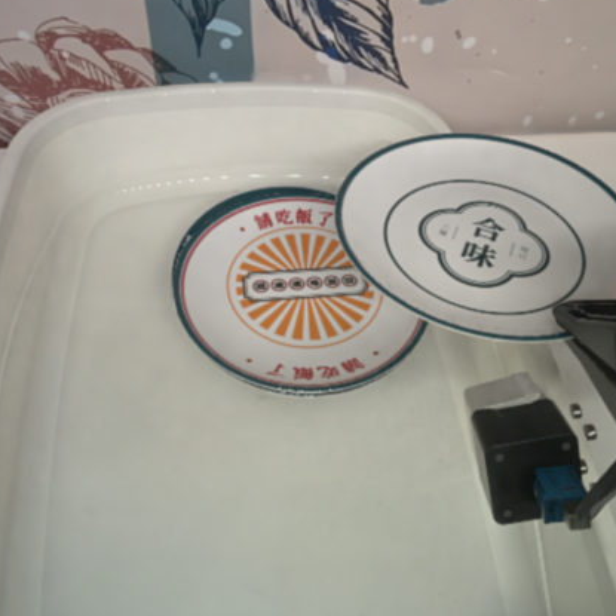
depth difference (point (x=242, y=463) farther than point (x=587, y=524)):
22.0cm.
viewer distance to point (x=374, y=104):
51.0cm.
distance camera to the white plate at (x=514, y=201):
39.9cm.
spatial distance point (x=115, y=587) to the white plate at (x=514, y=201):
32.3cm.
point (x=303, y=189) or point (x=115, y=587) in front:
Point (x=115, y=587).
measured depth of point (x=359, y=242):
36.0cm.
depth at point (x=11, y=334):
40.9cm.
